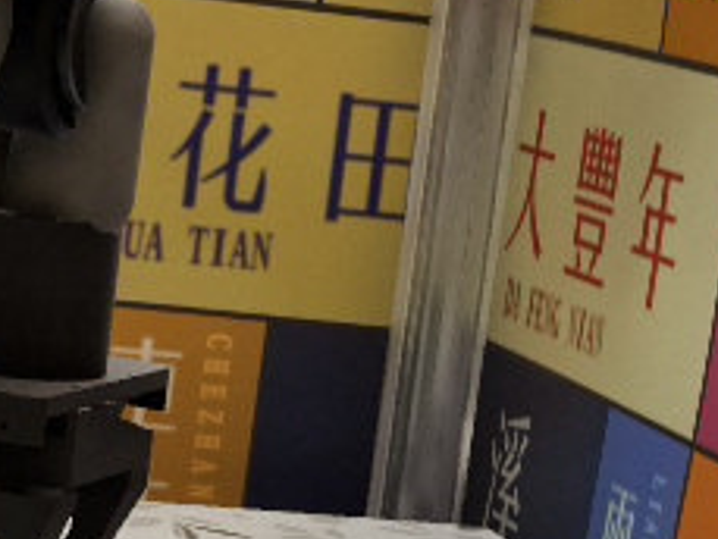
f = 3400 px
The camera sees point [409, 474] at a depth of 1.81 m.
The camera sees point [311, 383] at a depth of 1.83 m.
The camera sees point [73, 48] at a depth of 0.90 m.
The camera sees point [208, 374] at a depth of 1.81 m.
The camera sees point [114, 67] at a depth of 0.91 m.
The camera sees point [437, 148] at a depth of 1.81 m.
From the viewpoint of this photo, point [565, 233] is 1.72 m away.
